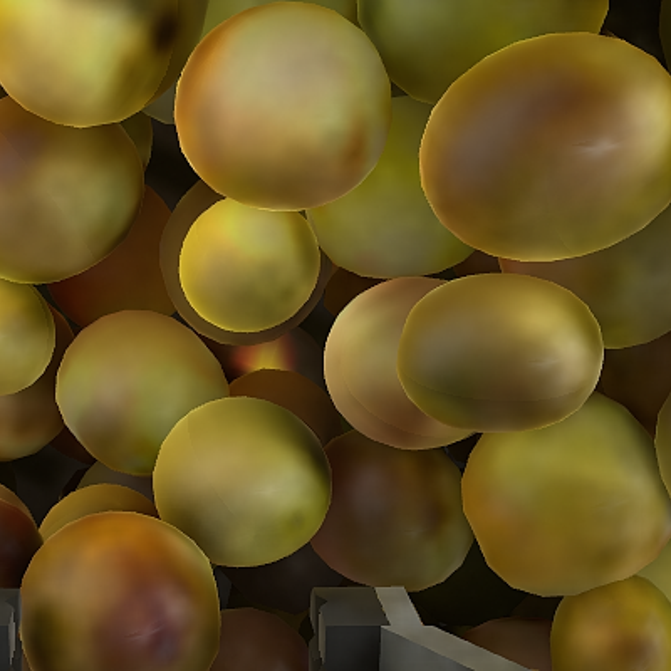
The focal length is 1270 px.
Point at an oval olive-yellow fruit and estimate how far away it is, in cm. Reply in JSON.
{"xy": [551, 187], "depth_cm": 16.5}
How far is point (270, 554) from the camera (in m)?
0.222
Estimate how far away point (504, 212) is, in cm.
16.9
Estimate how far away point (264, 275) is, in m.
0.215
